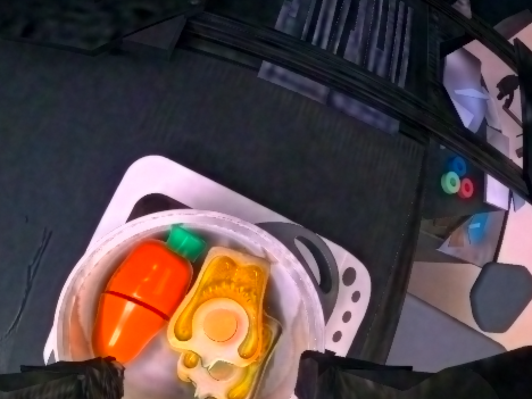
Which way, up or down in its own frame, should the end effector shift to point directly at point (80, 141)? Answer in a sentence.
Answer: In the gripper's own frame, pointing straight at point (80, 141) requires the gripper to move up.
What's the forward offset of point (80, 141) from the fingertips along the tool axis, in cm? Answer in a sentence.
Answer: To be level with point (80, 141), the gripper must still advance 11.6 cm.
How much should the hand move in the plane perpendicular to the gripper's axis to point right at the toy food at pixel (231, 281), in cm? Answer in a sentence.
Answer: Aligning the claw with the toy food at pixel (231, 281) in the gripper frame takes 0.9 cm right and 2.5 cm up.
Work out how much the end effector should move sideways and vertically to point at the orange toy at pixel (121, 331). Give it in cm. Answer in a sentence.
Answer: Centering the claw on the orange toy at pixel (121, 331) means moving it 4.3 cm left and 0.2 cm up.
